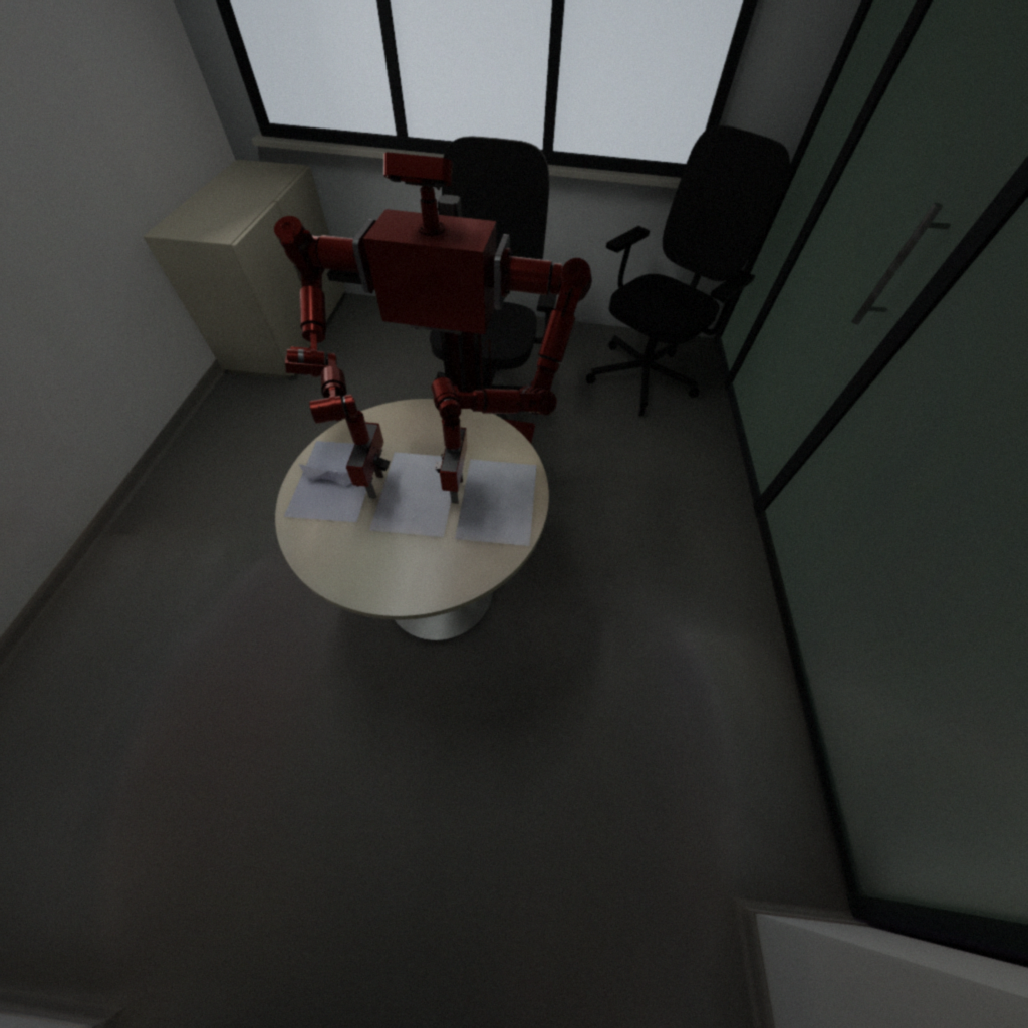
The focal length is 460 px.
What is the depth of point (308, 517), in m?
1.285
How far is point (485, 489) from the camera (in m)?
1.357
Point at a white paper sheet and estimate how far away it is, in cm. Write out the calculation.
Pixel: (494, 491)
Edges: (463, 499), (533, 505)
Size in the image = √((533 − 463)² + (505 − 499)²) = 70 px
Physical size ≈ 20.4 cm
Depth = focal length × physical size / size in the image = 460 × 20.4 / 70 = 134.1 cm
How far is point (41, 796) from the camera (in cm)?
147.1
